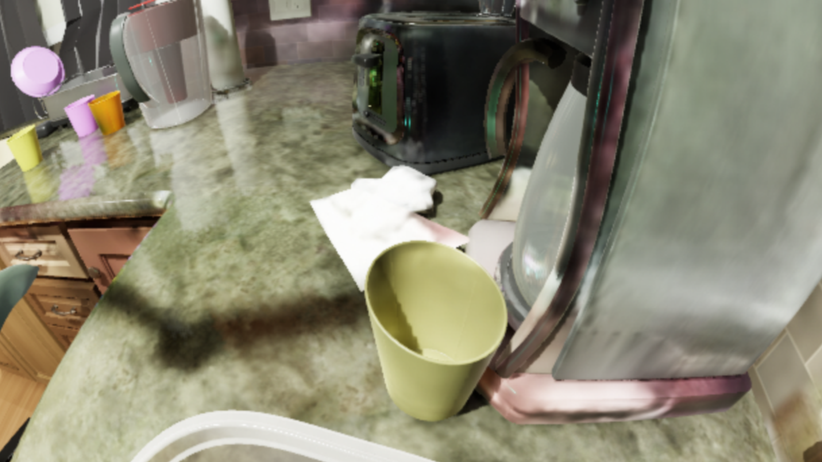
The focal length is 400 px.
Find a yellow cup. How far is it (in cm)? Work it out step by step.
Position in the image: (450, 330)
Endpoints: (421, 240), (460, 409)
Size in the image = √((460 - 421)² + (409 - 240)²) = 173 px
True size ≈ 10.7 cm
Distance from the camera = focal length · true size / size in the image = 400 · 10.7 / 173 = 24.7 cm
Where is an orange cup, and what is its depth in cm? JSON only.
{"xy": [114, 118], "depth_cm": 68.0}
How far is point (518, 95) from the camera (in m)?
0.26
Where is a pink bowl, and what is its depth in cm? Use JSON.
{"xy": [42, 77], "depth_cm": 70.8}
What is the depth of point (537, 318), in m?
0.20
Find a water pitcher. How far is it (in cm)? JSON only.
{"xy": [168, 72], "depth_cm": 58.1}
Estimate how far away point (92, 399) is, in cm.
25.2
